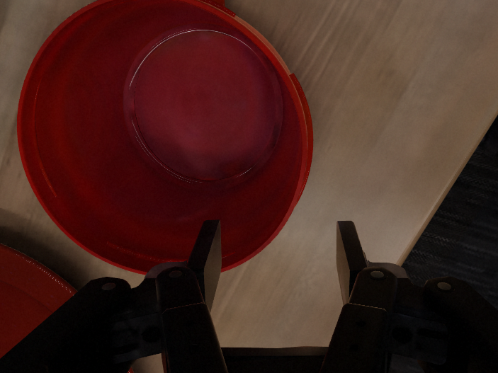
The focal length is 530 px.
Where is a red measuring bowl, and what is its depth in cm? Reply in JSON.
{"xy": [138, 150], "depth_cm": 32.5}
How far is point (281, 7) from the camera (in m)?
0.298
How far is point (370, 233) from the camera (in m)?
0.328
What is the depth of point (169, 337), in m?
0.124
